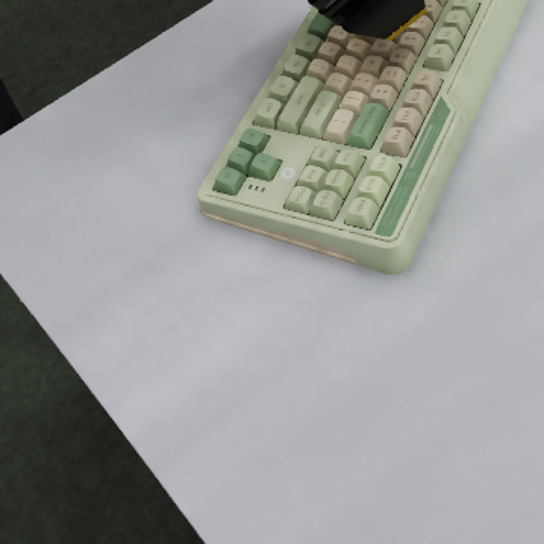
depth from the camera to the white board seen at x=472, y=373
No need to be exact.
59 centimeters, roughly.
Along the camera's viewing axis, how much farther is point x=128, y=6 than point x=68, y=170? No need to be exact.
That's about 106 centimeters.
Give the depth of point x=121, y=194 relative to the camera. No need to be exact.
The depth is 71 centimeters.
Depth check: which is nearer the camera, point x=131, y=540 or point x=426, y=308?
Point x=426, y=308 is nearer.
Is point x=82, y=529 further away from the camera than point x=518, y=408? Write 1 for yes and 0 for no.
1
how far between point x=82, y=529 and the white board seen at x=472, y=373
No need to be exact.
Approximately 80 centimeters.
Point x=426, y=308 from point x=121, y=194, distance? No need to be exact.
Straight line: 25 centimeters.
